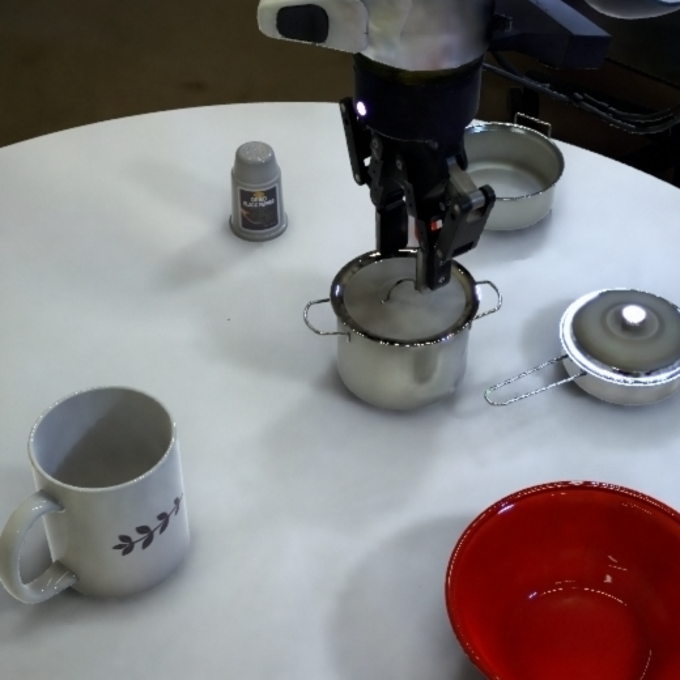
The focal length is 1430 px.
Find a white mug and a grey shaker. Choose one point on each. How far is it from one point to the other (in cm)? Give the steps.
White mug: at (106, 534), depth ~ 80.1 cm
Grey shaker: at (254, 208), depth ~ 106.9 cm
Difference in the image plane ~ 20.3 cm
Depth difference = 106.9 - 80.1 = 26.8 cm
Straight-line distance = sqrt(difference in the image plane**2 + depth difference**2) = sqrt(20.3**2 + 26.8**2) = 33.6 cm
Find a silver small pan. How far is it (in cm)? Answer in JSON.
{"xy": [632, 391], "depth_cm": 97.3}
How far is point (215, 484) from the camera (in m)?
0.911
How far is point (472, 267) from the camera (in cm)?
108.4
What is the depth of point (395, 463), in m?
0.934
